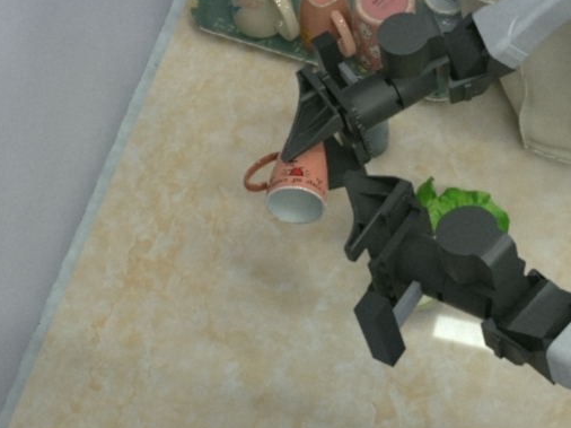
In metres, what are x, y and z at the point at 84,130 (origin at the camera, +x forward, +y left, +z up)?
(1.367, 0.277, 0.115)

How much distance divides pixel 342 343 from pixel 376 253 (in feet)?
0.81

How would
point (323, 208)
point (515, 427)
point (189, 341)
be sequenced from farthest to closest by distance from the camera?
1. point (189, 341)
2. point (515, 427)
3. point (323, 208)

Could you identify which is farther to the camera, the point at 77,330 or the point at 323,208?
the point at 77,330

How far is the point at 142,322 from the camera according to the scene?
1324 millimetres

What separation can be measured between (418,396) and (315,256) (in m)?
0.24

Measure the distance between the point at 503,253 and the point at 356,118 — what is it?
295 millimetres

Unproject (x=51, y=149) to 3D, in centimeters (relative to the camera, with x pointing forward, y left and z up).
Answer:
(127.9, 30.2, 8.3)

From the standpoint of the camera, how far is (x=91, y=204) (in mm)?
1433

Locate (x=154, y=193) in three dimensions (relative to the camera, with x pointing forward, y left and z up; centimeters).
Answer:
(141.6, 18.8, 2.9)

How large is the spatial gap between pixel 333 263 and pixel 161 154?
30.7 centimetres

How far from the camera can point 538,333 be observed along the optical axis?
88.7 cm

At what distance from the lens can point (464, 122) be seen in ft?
4.70

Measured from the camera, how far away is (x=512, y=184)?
1.38 m

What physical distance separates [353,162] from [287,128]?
301mm

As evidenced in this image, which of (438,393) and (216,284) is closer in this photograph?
(438,393)

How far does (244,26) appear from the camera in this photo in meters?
1.51

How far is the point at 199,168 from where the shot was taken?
1.43 meters

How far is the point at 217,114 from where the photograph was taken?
1472mm

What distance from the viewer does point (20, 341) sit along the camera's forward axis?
131.2cm

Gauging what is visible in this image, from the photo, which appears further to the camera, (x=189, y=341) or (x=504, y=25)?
(x=189, y=341)

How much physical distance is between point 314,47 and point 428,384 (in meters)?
0.44

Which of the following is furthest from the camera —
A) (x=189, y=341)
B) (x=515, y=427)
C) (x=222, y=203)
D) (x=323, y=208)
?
(x=222, y=203)
